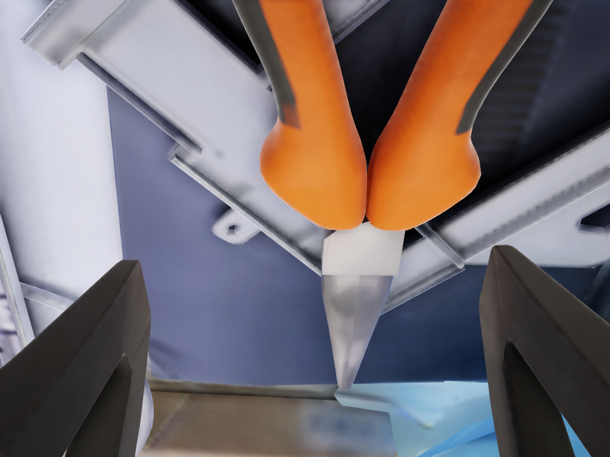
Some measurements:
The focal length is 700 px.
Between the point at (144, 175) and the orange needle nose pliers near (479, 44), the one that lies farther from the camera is the point at (144, 175).
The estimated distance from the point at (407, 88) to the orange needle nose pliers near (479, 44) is 2 cm.
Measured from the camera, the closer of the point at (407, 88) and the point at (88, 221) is the point at (407, 88).
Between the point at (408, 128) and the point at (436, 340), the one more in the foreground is the point at (408, 128).
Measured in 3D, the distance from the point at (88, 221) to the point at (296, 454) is 10 cm.
